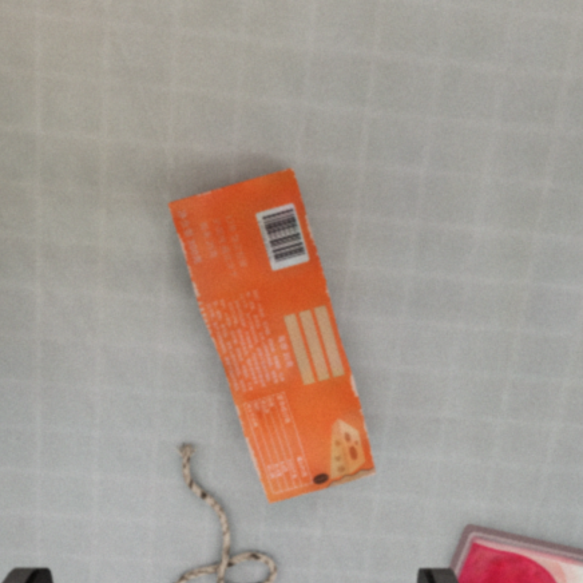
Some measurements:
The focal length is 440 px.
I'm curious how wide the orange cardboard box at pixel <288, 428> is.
84 mm.
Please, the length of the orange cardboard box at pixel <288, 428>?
225 mm.
